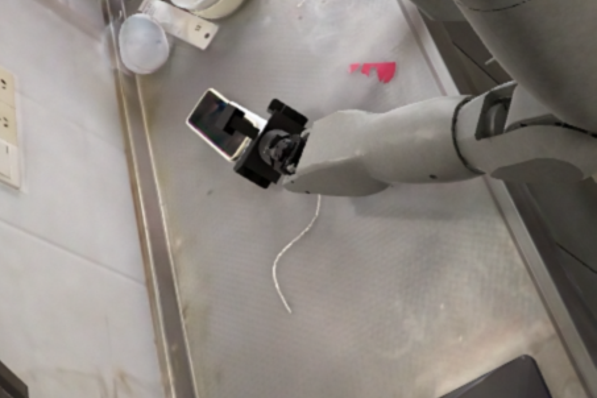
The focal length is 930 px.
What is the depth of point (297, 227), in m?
1.47
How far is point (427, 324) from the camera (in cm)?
123.9
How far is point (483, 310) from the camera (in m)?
1.19
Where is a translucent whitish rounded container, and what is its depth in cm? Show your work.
Location: (141, 53)
Edge pixels: (143, 13), (143, 73)
Size in the image = 73 - 13 = 60 px
Actual size ≈ 12.7 cm
Distance = focal length · actual size / size in the image = 930 · 12.7 / 60 = 196.8 cm
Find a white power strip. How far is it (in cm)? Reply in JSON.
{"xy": [187, 28], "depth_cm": 188.9}
